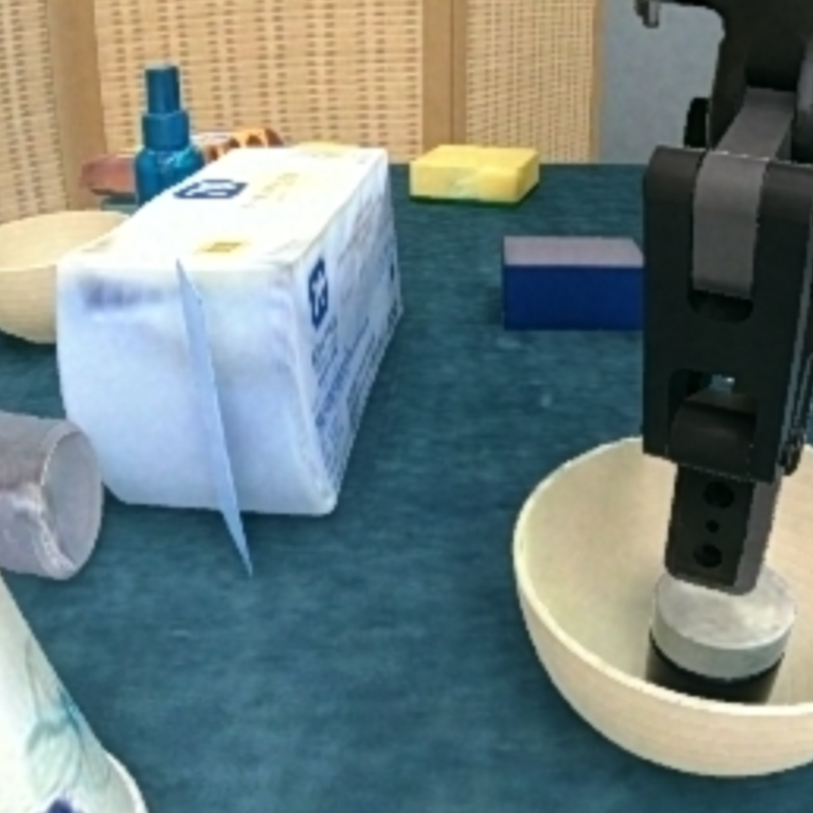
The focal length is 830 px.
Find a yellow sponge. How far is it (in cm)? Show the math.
Position in the image: (477, 171)
Opposite edges: (409, 176), (538, 176)
Size in pixels = 538 - 409 = 129 px
Real size ~ 12.1 cm
Distance = focal length * real size / size in pixels = 830 * 12.1 / 129 = 77.9 cm
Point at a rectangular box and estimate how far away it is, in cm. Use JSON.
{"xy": [565, 285], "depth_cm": 47.2}
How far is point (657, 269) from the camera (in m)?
0.122
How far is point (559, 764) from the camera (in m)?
0.204
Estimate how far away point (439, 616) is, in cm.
26.0
